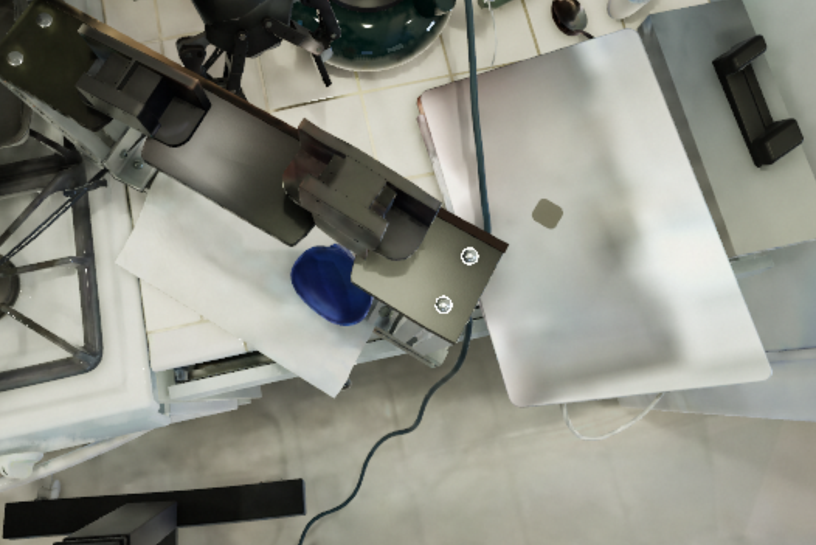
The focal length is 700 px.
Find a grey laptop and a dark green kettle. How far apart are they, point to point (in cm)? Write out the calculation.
Grey laptop: at (591, 292), depth ≈ 69.8 cm
Dark green kettle: at (363, 34), depth ≈ 75.7 cm
Gap in the image plane ≈ 35.0 cm
Depth gap = 75.7 - 69.8 = 5.9 cm
Straight-line distance = √(gap in the image plane² + depth gap²) = √(35.0² + 5.9²) = 35.5 cm
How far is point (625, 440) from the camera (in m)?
1.58
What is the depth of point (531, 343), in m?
0.72
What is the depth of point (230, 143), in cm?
52.9
